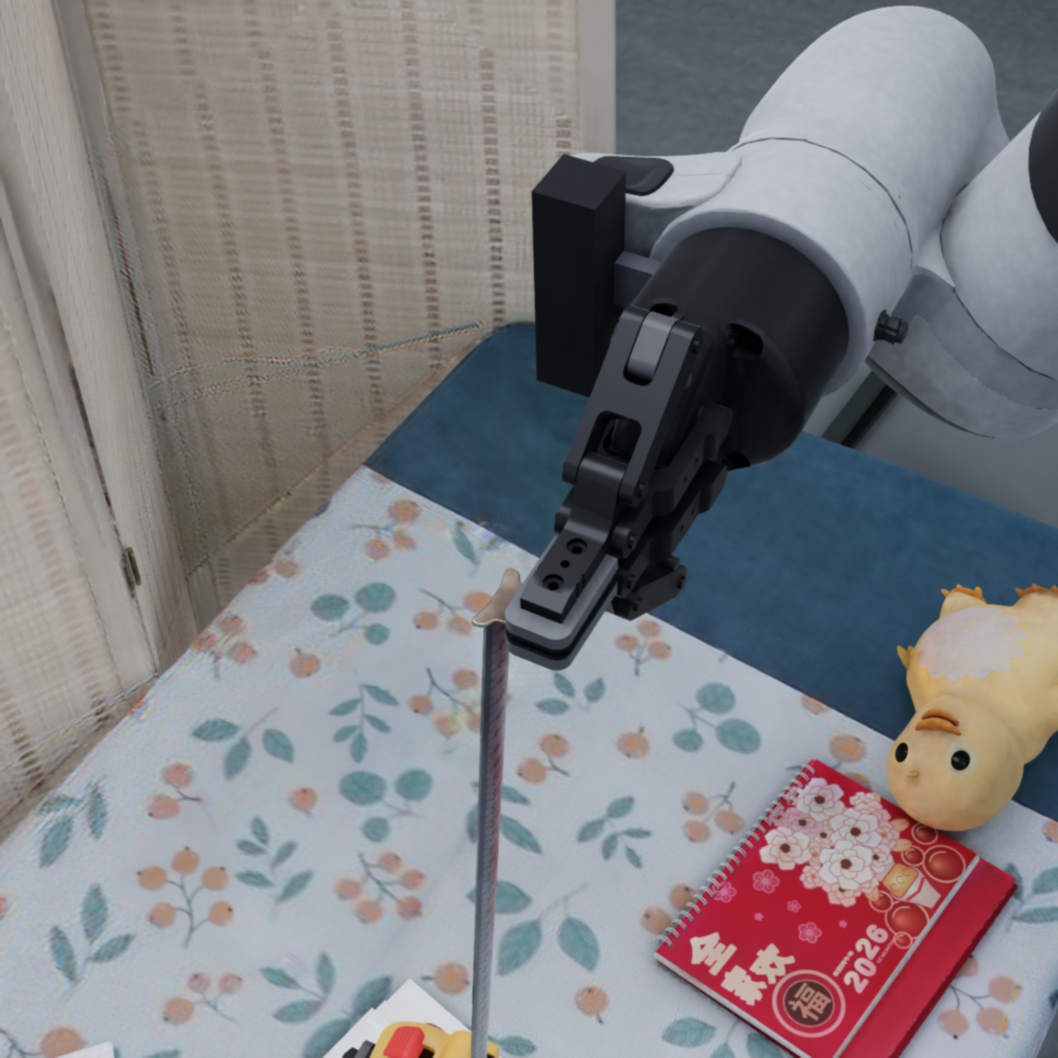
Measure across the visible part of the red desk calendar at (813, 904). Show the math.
Physical size ≈ 17.7 cm
Opposite edges: (733, 848), (943, 994)
Size in pixels = √((943 - 733)² + (994 - 848)²) = 256 px
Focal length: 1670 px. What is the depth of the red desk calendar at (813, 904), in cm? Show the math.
Distance from the camera = focal length × physical size / size in pixels = 1670 × 17.7 / 256 = 115.5 cm
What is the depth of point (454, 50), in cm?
144.8
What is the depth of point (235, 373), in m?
1.753
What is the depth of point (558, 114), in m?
1.482
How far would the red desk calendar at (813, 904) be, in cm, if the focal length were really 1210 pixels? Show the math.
Distance from the camera = focal length × physical size / size in pixels = 1210 × 17.7 / 256 = 83.7 cm
